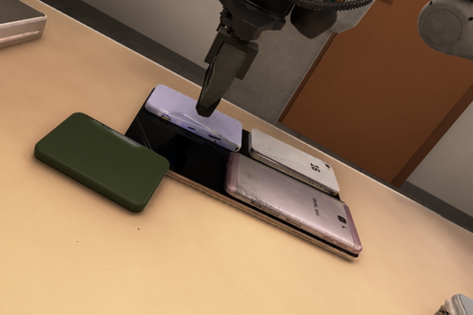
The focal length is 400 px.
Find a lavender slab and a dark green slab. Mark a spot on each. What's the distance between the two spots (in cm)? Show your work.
Lavender slab: at (166, 99), depth ≈ 45.4 cm
Dark green slab: at (127, 166), depth ≈ 32.5 cm
Gap in the image plane ≈ 6.0 cm
Depth gap = 45.4 − 32.5 = 12.9 cm
Total distance = √(gap in the image plane² + depth gap²) = √(6.0² + 12.9²) = 14.2 cm
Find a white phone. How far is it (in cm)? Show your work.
Pixel: (288, 165)
Edge pixels: (248, 140), (337, 183)
Apparent size = √((337 − 248)² + (183 − 140)²) = 99 px
Actual size ≈ 11.5 cm
Distance from the camera = focal length × actual size ÷ apparent size = 400 × 11.5 ÷ 99 = 46.5 cm
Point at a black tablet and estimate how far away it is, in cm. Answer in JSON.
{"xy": [200, 173], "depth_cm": 37.3}
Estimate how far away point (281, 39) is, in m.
0.612
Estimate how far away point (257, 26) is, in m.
0.341
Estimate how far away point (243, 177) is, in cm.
38.5
